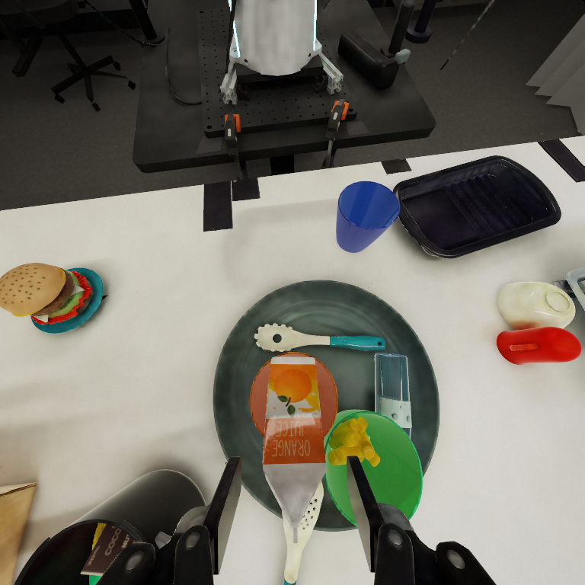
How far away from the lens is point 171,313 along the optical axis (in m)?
0.293

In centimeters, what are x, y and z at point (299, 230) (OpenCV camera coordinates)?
(1.2, -10.4, 34.0)

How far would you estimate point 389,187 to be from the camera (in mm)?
369

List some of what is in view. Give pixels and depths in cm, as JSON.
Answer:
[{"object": "toy burger", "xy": [20, 293], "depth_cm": 23.3}, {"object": "orange juice carton", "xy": [287, 423], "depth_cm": 14.1}, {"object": "upturned cream bowl", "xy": [520, 298], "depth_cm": 27.1}, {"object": "blue cup", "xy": [365, 208], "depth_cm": 30.5}, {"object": "black tray", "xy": [484, 190], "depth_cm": 36.2}]

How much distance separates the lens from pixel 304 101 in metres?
0.410

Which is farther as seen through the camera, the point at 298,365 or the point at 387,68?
the point at 387,68

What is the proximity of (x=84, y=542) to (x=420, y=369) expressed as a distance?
0.375 metres

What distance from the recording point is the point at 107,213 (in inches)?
13.94

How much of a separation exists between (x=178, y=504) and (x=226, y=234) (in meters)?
0.327

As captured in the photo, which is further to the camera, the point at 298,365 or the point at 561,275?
the point at 561,275

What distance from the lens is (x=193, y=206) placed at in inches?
14.11

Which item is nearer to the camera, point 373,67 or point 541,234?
point 541,234

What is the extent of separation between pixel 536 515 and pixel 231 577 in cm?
32.6

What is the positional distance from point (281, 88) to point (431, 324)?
21.20 inches

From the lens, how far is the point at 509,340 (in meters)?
0.261

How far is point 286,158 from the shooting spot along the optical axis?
2.006ft

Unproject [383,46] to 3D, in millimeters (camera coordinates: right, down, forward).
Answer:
(222, -601, 493)

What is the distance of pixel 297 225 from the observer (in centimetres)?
34.3
